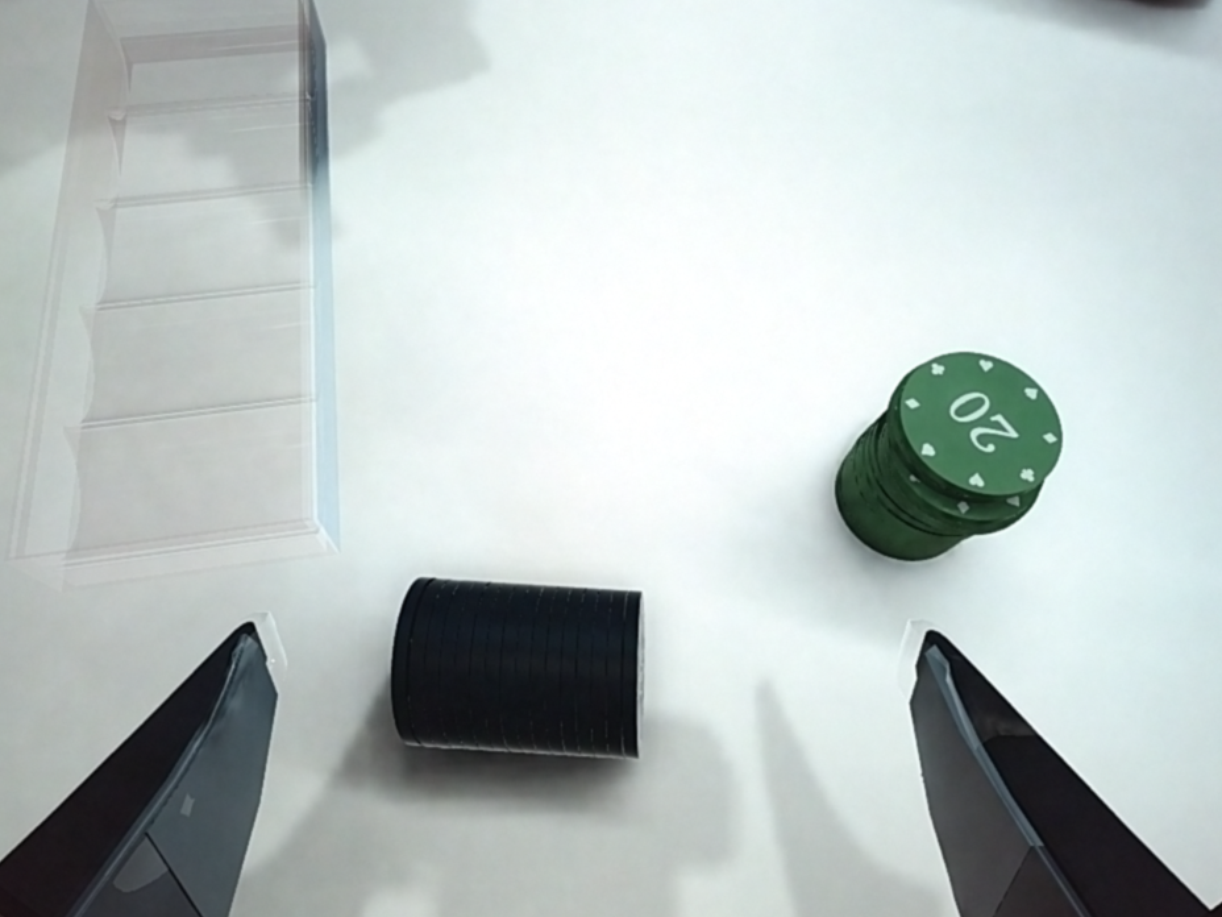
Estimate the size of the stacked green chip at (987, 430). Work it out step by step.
Actual span ≈ 3.8 cm
Endpoints: (908, 378), (1049, 472)
Span in the image = sqrt((1049 - 908)^2 + (472 - 378)^2) = 169 px
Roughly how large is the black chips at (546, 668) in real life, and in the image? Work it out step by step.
Actual span ≈ 5.5 cm
Endpoints: (391, 659), (643, 674)
Span in the image = sqrt((643 - 391)^2 + (674 - 659)^2) = 252 px
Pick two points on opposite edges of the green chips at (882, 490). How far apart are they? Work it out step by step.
Actual span ≈ 3.8 cm
Endpoints: (852, 446), (929, 558)
Span in the image = sqrt((929 - 852)^2 + (558 - 446)^2) = 136 px
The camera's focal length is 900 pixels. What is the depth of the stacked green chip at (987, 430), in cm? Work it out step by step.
Distance from the camera = focal length * actual span / span in the image = 900 * 3.8 / 169 = 20.2 cm
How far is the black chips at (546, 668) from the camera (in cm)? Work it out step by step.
Distance from the camera = focal length * actual span / span in the image = 900 * 5.5 / 252 = 19.6 cm
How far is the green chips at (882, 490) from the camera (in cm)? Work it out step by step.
Distance from the camera = focal length * actual span / span in the image = 900 * 3.8 / 136 = 25.1 cm
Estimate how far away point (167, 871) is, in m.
0.10
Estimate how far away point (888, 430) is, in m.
0.22
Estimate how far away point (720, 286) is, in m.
0.29
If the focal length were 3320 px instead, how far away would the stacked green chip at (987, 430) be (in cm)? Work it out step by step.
Distance from the camera = focal length * actual span / span in the image = 3320 * 3.8 / 169 = 74.7 cm
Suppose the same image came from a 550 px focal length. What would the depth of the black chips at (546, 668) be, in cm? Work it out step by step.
Distance from the camera = focal length * actual span / span in the image = 550 * 5.5 / 252 = 12.0 cm
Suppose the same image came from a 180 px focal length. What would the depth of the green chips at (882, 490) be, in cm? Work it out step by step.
Distance from the camera = focal length * actual span / span in the image = 180 * 3.8 / 136 = 5.0 cm
